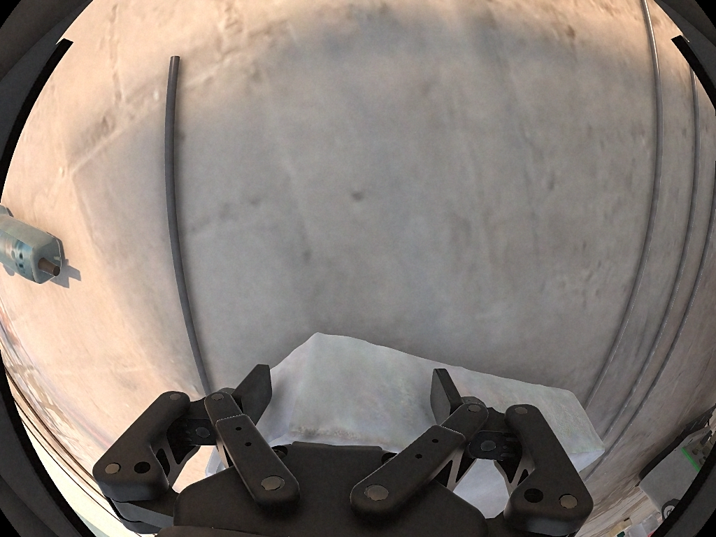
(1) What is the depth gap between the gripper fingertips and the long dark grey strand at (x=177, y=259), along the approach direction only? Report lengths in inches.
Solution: approx. 1.3 inches
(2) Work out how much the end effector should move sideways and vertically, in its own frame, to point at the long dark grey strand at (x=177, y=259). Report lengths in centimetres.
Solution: 13.1 centimetres left and 6.3 centimetres up
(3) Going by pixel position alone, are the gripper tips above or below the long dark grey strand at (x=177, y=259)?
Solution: below
